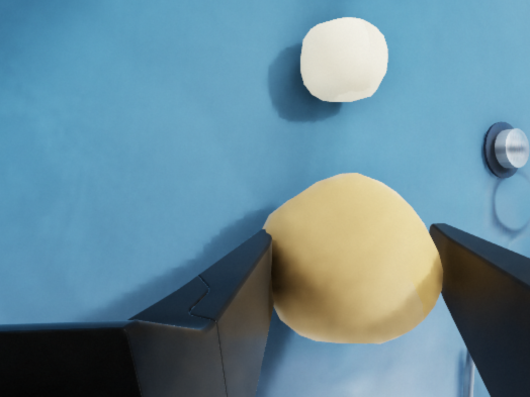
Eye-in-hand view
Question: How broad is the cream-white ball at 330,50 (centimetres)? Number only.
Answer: 3

